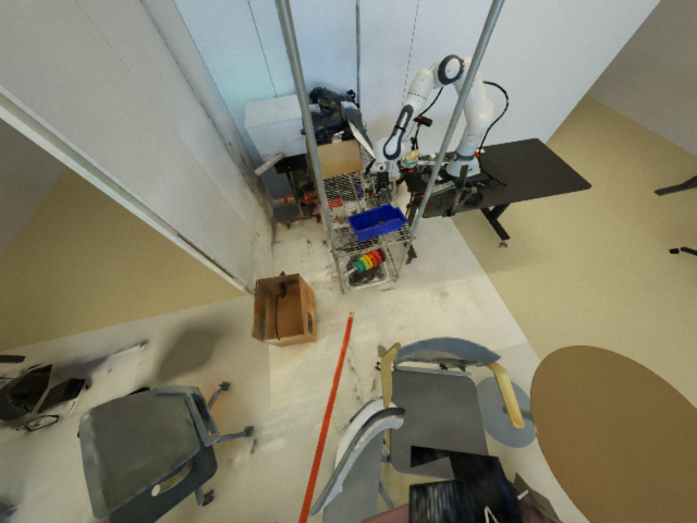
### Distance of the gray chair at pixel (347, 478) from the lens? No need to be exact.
0.9 m

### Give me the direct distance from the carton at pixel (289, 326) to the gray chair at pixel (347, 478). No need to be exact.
1.0 m

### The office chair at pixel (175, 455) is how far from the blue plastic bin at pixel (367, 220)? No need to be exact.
1.5 m

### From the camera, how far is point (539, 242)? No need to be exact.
2.0 m

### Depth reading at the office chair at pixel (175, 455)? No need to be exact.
0.9 m

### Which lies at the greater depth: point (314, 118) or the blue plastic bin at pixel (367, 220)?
point (314, 118)

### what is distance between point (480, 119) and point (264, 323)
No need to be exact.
1.8 m

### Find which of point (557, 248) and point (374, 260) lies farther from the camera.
point (557, 248)

